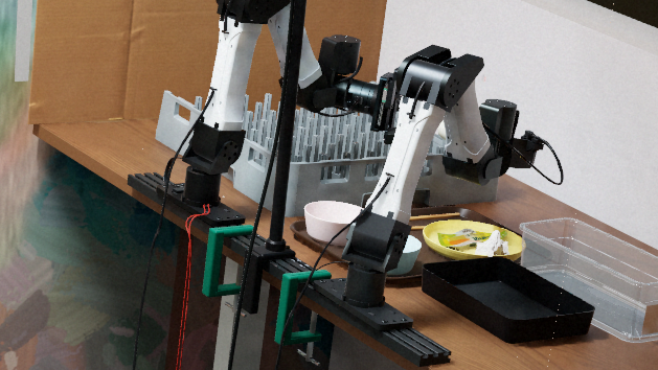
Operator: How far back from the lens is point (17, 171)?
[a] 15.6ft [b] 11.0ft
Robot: a
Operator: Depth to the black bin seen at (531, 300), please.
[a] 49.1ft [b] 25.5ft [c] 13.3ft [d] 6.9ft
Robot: c
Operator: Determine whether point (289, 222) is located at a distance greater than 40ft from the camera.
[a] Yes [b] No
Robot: b
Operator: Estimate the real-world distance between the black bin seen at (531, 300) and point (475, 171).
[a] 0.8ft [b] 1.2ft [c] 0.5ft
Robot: a
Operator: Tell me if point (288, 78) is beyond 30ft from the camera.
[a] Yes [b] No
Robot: b
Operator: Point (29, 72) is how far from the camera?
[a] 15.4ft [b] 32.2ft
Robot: a
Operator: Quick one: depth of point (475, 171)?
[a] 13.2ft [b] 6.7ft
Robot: a
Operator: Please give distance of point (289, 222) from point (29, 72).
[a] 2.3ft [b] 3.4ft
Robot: a
